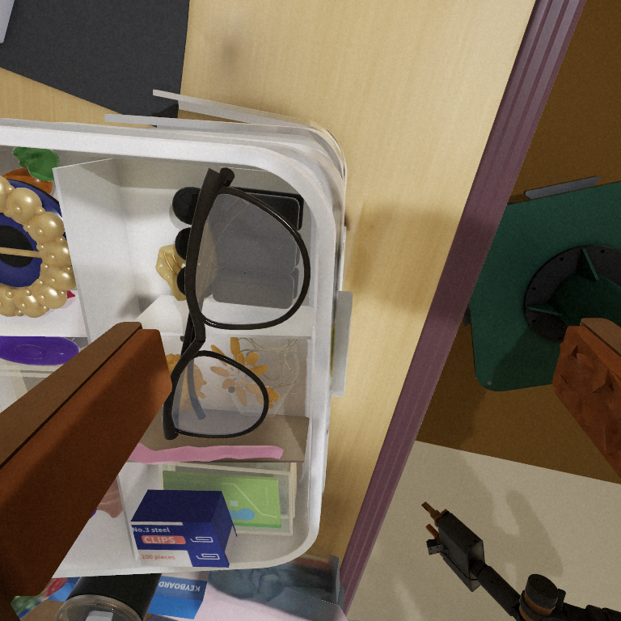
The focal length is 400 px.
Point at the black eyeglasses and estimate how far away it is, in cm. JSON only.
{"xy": [263, 238], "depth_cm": 15.2}
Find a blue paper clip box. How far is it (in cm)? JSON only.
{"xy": [199, 543], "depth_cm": 23.1}
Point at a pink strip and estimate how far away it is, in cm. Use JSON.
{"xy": [181, 452], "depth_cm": 22.3}
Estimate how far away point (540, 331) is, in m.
0.994
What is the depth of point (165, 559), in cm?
23.5
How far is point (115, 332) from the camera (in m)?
0.063
